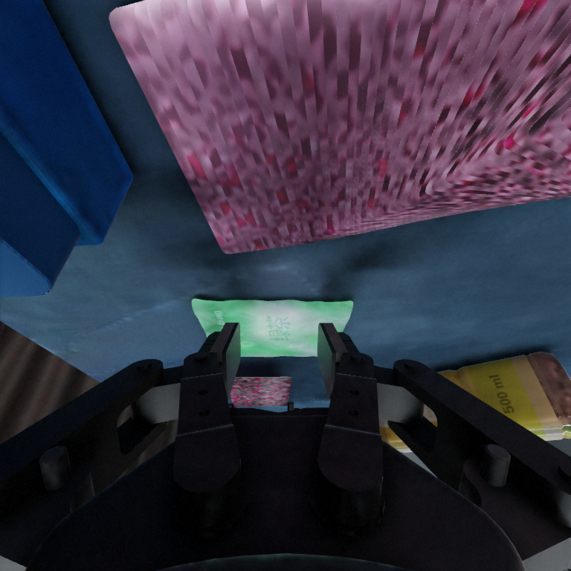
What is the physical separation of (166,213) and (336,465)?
10.9 centimetres

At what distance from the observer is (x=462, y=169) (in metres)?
0.104

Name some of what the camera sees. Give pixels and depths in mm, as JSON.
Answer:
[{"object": "pink card", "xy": [139, 38], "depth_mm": 74}]

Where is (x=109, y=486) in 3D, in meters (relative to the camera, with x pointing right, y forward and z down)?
(-0.036, 0.060, 0.041)

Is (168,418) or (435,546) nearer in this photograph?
(435,546)

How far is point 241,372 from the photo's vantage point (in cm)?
27.5

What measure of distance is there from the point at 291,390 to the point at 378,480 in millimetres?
285

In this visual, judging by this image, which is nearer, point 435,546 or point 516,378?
point 435,546

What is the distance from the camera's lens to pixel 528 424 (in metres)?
0.218

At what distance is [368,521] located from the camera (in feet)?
0.170

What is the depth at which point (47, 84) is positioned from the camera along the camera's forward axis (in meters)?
0.069

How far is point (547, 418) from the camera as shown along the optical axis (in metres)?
0.213

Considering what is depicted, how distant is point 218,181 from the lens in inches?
4.21

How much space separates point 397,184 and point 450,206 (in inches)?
1.06

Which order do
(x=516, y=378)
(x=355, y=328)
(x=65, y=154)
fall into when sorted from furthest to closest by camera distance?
(x=516, y=378), (x=355, y=328), (x=65, y=154)

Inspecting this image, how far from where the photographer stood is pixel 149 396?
100mm

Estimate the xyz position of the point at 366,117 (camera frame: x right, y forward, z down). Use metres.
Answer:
(0.024, 0.090, -0.051)

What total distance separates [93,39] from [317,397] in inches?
13.59
